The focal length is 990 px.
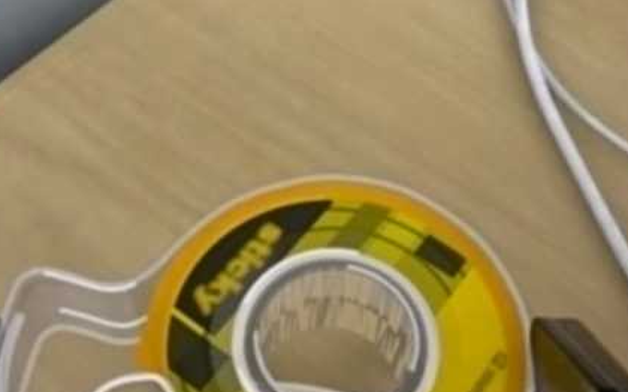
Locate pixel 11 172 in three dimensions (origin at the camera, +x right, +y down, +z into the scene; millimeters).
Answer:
(-80, -6, 260)

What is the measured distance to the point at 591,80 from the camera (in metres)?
0.287

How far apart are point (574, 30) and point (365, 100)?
71 millimetres

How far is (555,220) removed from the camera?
26.0 cm

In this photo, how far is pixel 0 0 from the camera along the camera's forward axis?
29.4 centimetres

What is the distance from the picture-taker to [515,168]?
10.57 inches

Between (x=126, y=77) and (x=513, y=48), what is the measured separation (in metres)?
0.114

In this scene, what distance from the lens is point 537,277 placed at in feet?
0.822

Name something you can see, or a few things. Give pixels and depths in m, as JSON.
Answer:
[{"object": "tape dispenser", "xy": [310, 270], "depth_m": 0.140}]

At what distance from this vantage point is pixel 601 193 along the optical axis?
0.870ft

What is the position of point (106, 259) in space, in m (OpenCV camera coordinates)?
(-0.052, 0.016, 0.248)

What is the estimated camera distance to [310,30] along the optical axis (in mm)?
292

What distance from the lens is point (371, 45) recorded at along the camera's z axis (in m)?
0.290

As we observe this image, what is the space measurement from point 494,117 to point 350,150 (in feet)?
0.141

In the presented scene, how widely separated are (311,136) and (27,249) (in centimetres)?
8.0
